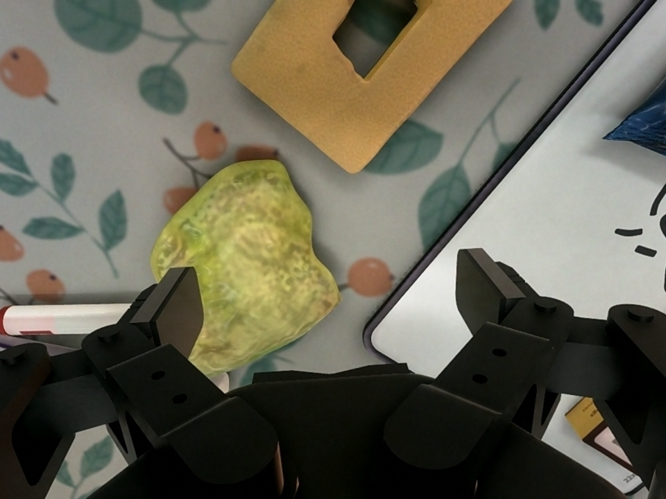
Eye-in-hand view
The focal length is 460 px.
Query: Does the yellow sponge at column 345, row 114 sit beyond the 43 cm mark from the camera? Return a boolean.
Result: false
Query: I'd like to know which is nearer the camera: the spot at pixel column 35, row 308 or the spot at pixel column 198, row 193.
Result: the spot at pixel column 198, row 193
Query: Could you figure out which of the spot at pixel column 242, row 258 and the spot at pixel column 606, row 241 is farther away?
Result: the spot at pixel column 606, row 241
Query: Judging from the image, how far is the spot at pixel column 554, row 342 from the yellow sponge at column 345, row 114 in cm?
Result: 12.5 cm
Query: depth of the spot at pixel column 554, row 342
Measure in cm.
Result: 9.3 cm
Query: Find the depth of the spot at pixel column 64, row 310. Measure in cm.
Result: 23.8 cm
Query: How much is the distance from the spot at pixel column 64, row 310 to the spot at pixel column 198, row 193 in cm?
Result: 10.4 cm
